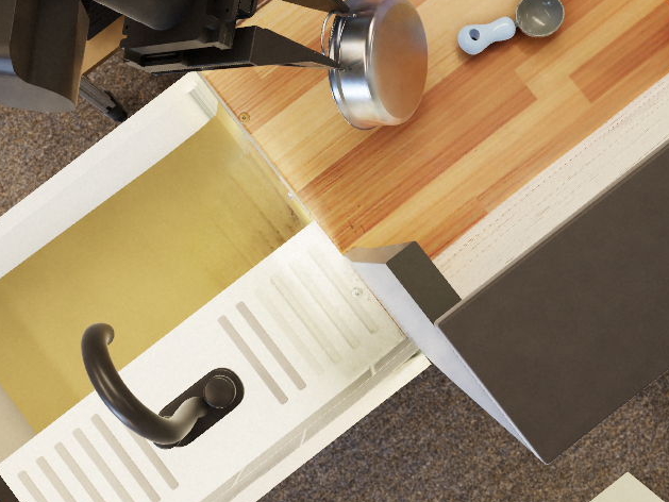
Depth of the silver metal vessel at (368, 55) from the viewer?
About 44.7 cm

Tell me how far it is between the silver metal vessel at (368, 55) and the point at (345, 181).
About 12.4 cm

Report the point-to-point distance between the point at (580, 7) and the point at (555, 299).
About 44.2 cm

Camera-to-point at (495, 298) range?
About 18.6 cm

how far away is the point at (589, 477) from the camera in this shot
About 104.7 cm

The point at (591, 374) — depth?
About 18.5 cm

